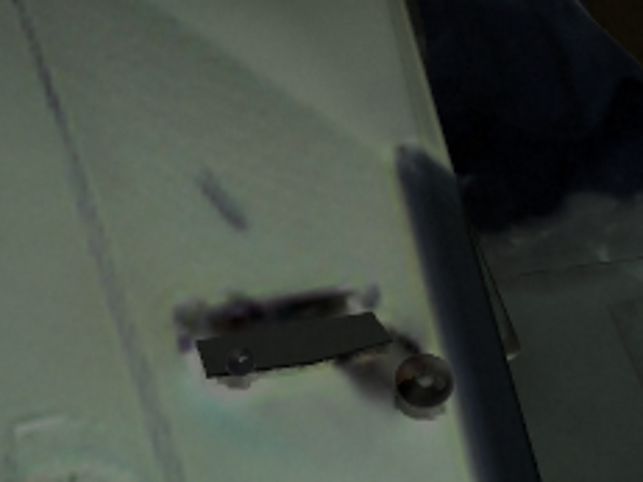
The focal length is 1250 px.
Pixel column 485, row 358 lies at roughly 17.6 centimeters from the camera.
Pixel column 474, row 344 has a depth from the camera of 17.5 centimeters.
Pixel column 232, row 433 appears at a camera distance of 16.3 centimeters.
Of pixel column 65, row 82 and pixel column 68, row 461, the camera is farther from pixel column 65, row 82.
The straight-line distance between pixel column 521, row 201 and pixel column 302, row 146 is 25.5 centimeters.
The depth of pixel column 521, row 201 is 43.4 centimeters.
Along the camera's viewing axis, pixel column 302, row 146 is 18.9 centimeters out.
